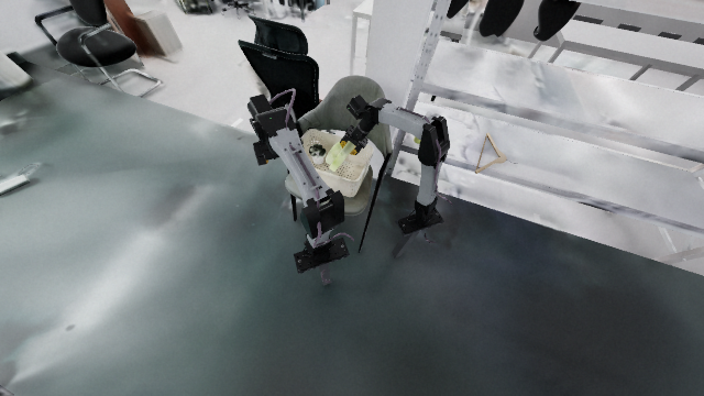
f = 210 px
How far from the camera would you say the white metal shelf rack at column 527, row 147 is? Approximately 152.6 cm
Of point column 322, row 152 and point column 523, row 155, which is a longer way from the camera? Point column 523, row 155
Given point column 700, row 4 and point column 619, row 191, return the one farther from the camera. Point column 619, row 191
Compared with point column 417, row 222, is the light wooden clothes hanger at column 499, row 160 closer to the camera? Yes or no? No
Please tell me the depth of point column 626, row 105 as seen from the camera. Approximately 110.8 cm
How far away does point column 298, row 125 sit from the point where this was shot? Approximately 105.2 cm
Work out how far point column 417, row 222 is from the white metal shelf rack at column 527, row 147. Approximately 121.5 cm
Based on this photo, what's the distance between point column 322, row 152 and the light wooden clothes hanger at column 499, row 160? Approximately 117.1 cm
